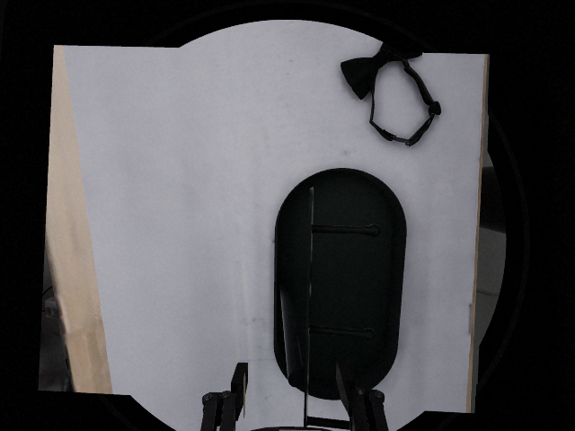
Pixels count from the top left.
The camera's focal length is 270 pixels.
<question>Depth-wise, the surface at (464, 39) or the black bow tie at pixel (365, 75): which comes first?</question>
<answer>the surface at (464, 39)</answer>
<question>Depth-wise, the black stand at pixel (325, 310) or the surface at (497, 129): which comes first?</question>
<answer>the surface at (497, 129)</answer>
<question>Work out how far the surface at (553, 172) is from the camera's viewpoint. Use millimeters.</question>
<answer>14 mm</answer>
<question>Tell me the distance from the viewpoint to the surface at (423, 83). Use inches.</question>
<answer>12.5 in</answer>
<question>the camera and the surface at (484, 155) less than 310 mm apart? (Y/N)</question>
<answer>N</answer>
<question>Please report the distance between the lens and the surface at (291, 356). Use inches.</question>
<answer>7.5 in</answer>
